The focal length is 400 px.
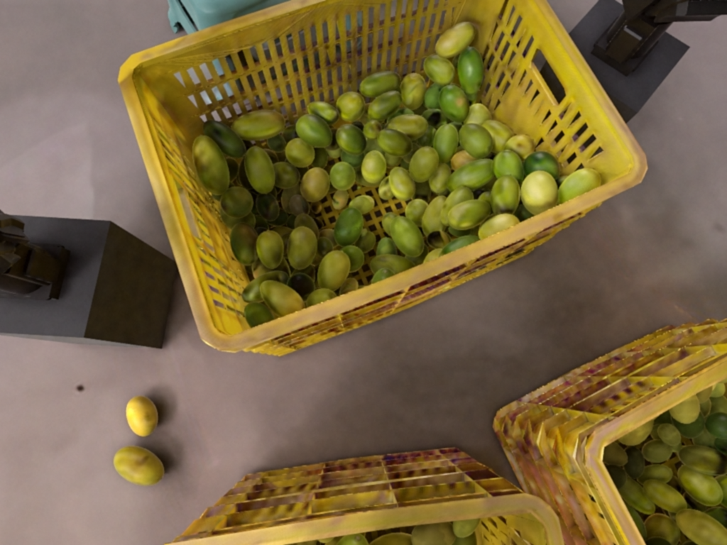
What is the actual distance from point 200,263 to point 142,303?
21.5cm

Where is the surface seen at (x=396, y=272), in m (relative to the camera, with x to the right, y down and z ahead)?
(0.048, 0.001, 0.586)

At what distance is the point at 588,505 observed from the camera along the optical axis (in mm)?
402

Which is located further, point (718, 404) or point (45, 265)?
point (718, 404)

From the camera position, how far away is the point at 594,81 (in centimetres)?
44.9

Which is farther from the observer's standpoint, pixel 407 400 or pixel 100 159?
pixel 100 159

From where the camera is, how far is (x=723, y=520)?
0.53m

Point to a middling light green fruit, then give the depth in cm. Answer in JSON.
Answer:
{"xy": [540, 189], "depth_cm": 48.8}

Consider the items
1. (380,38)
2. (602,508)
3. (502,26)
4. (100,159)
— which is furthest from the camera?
(380,38)

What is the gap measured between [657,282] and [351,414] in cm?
54.7

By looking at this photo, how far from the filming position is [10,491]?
579mm

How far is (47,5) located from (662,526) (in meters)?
1.36

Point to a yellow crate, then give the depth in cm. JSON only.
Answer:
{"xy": [190, 237], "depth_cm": 41.8}

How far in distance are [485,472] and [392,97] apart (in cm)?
50.8

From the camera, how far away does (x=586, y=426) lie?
16.22 inches

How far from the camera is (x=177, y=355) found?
24.78 inches

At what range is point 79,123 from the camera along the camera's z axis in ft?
2.40

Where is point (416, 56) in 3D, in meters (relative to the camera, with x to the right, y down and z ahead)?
(0.082, -0.334, 0.623)

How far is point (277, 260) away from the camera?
54.5 centimetres
